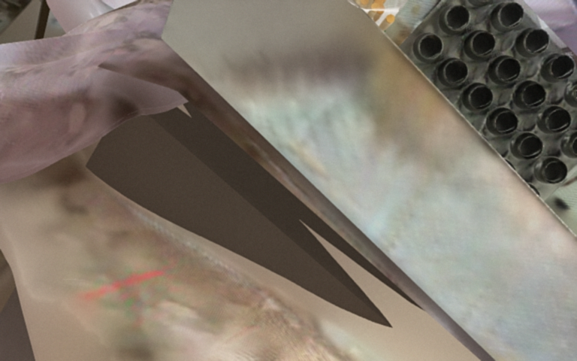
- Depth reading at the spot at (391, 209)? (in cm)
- The camera is 26.3 centimeters from the spot at (391, 209).
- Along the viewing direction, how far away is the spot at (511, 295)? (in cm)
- 25.5 centimeters or so.
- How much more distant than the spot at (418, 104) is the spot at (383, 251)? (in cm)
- Around 6.9 centimeters deeper.
